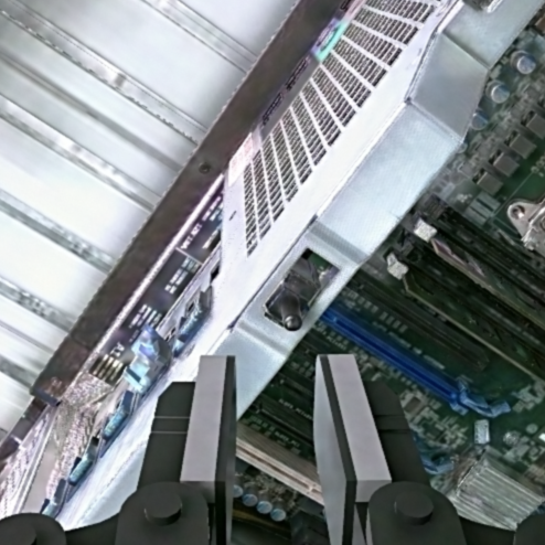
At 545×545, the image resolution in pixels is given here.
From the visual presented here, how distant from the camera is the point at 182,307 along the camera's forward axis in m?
0.332

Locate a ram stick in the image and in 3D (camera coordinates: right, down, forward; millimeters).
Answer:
[506,344], at (105, 32, 328)

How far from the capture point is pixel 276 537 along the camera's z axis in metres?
0.390

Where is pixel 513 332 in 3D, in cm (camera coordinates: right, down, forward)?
(11.4, 2.8, 34.6)

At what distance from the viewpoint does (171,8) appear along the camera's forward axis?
0.316 meters

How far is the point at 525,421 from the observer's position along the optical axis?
372 millimetres

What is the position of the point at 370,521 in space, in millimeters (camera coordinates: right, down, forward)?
(13, 33, 97)

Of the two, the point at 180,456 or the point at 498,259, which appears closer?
the point at 180,456

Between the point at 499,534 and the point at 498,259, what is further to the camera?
the point at 498,259

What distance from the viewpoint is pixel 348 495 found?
0.350 ft

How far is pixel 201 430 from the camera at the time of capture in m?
0.115

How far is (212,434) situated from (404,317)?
229 millimetres

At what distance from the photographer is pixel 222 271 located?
21.1 cm

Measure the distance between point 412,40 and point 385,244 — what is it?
163 millimetres

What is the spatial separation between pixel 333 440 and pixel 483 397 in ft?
0.877

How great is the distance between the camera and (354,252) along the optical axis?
0.166 meters

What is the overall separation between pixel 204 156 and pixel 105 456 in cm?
14.6
